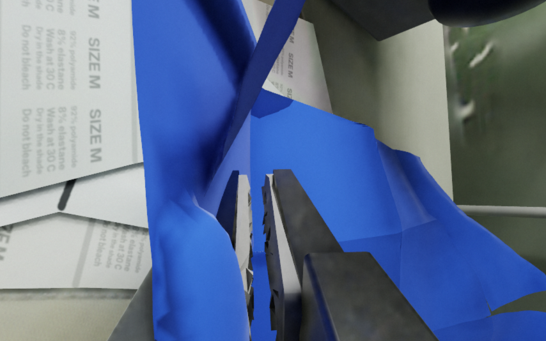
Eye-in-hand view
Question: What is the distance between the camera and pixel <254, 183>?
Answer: Roughly 11 cm.

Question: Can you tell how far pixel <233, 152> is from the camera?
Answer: The depth is 7 cm.

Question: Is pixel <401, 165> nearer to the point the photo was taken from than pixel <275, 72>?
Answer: No

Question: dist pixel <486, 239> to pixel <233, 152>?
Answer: I get 26 cm.

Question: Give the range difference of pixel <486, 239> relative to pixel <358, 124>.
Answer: It's 8 cm farther away.

